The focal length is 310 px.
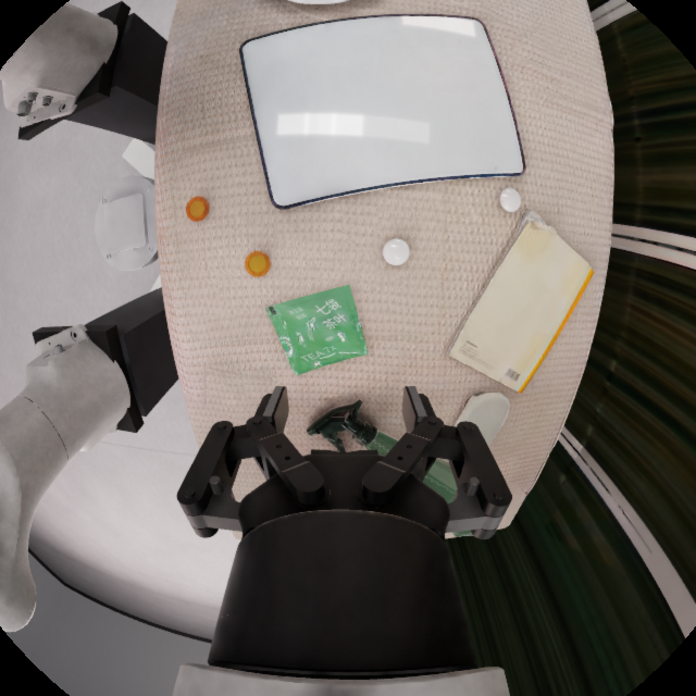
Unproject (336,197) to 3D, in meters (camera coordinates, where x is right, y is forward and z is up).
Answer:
(-0.012, 0.297, 0.159)

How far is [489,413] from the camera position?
0.409 meters

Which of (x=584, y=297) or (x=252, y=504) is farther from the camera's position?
(x=584, y=297)

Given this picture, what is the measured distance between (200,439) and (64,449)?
0.215m

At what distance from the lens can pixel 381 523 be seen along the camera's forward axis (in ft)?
0.235

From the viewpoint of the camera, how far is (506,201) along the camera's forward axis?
29.2cm

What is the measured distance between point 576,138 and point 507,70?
129 mm

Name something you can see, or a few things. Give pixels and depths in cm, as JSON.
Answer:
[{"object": "cream book", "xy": [495, 335], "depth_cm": 36.0}, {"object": "whiteboard", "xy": [312, 119], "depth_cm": 26.0}, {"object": "green packet", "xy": [309, 335], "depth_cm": 35.3}]

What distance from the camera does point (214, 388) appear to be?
0.388 m

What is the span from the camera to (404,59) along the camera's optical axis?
23.0 centimetres

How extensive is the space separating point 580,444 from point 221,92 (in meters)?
1.063

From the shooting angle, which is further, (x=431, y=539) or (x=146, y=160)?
(x=146, y=160)

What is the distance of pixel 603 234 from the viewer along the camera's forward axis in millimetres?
309

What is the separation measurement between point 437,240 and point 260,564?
335 millimetres

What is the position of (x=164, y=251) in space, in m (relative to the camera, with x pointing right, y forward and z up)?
(-0.222, 0.314, 0.117)

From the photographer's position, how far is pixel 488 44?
0.694ft

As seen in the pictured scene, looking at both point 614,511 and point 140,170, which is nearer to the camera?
point 614,511

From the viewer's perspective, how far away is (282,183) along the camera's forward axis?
288 mm
